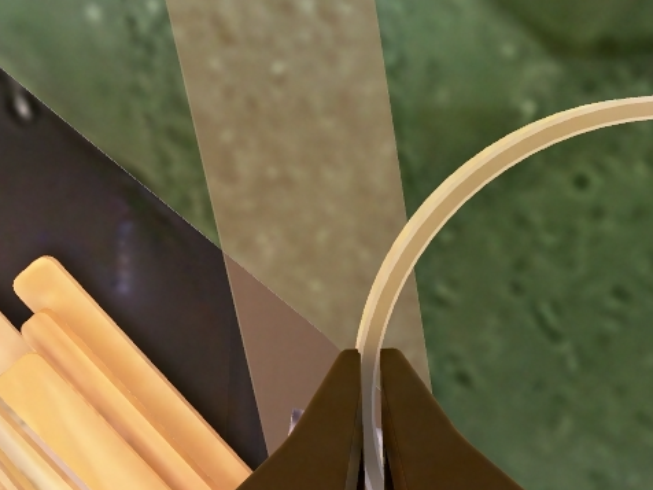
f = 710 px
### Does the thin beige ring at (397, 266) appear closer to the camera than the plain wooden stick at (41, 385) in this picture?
yep

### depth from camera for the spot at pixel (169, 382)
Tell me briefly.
I'd estimate 15.2cm.

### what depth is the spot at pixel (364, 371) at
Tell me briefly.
Roughly 11.2cm.

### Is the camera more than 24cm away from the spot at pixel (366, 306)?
nope

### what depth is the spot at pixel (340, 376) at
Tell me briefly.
Approximately 10.1cm.

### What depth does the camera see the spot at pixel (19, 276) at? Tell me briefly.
14.8cm or so.

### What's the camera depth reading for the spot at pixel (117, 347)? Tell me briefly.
I'd say 15.0cm.

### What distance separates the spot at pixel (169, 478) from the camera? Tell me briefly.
Close to 15.4cm.

